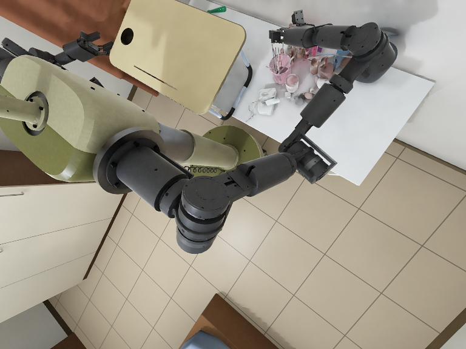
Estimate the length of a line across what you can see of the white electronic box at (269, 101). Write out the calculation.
Real size: about 11.8 cm
Opposite edges: (269, 88), (269, 114)
Apparent size = 114 - 88 = 26 px
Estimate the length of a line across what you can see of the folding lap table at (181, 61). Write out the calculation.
Real size: about 34.6 cm
Opposite edges: (168, 97), (202, 10)
Apparent size = sqrt((202 - 168)^2 + (97 - 10)^2) = 93 px
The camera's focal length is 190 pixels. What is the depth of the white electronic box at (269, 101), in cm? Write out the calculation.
Distance from the camera = focal length * real size / apparent size = 190 * 11.8 / 26 = 86.2 cm
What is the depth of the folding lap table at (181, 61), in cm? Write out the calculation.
Distance from the camera = focal length * real size / apparent size = 190 * 34.6 / 93 = 70.7 cm
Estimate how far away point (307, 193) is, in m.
1.576
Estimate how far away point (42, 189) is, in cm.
140.5
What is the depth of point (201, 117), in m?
1.894
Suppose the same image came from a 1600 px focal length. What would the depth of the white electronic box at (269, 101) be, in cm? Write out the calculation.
Distance from the camera = focal length * real size / apparent size = 1600 * 11.8 / 26 = 726.2 cm
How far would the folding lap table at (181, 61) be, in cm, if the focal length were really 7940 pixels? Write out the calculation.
Distance from the camera = focal length * real size / apparent size = 7940 * 34.6 / 93 = 2954.0 cm
